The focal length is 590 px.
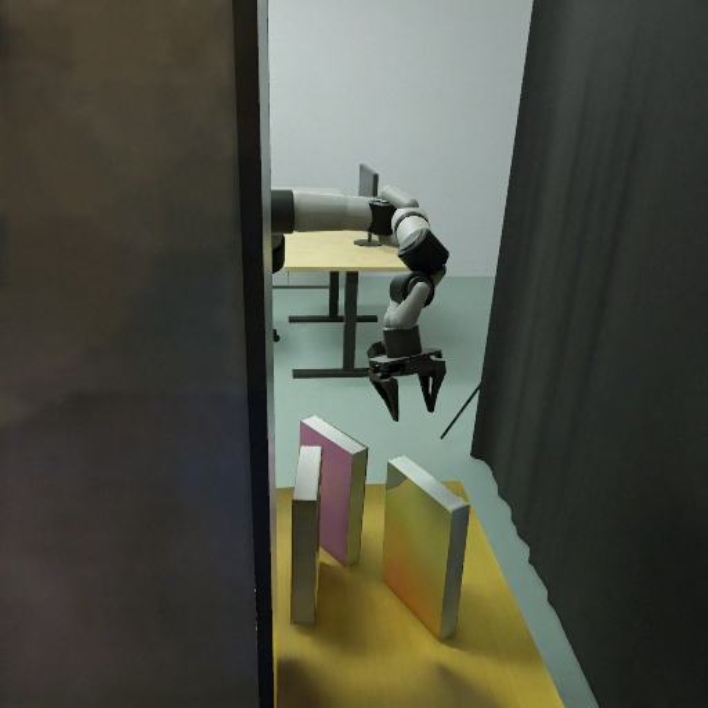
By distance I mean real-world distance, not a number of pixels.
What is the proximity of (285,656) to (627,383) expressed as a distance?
3.698 feet

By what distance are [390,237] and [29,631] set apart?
2.850 feet

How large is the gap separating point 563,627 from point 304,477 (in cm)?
144.1

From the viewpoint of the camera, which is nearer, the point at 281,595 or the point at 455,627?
the point at 455,627

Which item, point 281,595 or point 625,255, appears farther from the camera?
point 625,255

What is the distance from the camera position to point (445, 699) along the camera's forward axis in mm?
924

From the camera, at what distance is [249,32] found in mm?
375

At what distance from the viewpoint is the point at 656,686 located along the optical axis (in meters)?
1.45

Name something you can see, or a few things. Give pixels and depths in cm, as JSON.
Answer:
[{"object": "book", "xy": [426, 517], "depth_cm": 98.1}]

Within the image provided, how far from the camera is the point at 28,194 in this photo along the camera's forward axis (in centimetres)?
40.0

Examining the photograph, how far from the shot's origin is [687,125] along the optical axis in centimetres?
135.0

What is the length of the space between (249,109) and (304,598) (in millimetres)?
854

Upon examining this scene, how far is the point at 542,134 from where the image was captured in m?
2.22

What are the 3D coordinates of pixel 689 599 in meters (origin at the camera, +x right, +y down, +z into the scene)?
(0.742, 0.543, 1.314)

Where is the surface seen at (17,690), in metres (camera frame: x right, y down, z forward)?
(-0.325, 0.325, 0.573)

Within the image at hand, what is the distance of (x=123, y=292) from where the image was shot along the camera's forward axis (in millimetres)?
434

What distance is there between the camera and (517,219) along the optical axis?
2441 mm

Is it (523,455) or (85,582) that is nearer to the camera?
(85,582)
